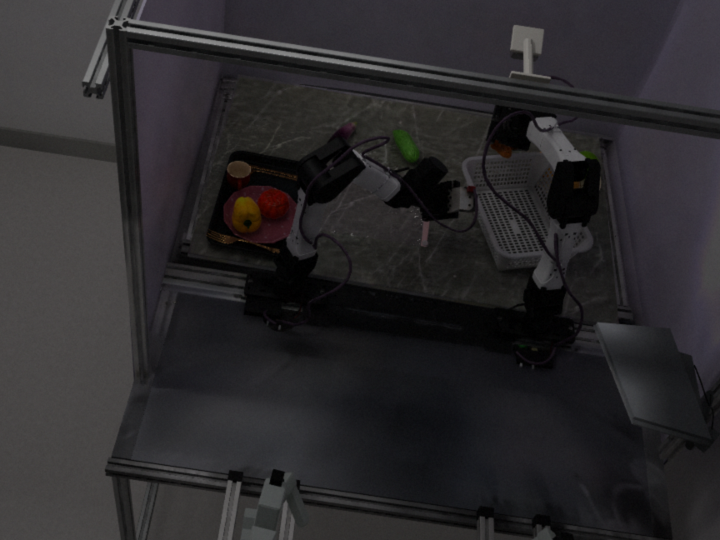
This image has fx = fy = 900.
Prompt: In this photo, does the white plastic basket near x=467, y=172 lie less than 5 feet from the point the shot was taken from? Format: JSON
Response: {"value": false}

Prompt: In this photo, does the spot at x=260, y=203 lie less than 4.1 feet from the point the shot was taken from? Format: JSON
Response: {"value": false}

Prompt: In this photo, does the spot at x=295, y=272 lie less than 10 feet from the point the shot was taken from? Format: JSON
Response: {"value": true}

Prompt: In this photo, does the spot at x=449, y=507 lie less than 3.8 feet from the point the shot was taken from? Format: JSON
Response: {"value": false}

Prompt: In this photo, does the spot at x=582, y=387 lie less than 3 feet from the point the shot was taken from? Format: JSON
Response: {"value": false}

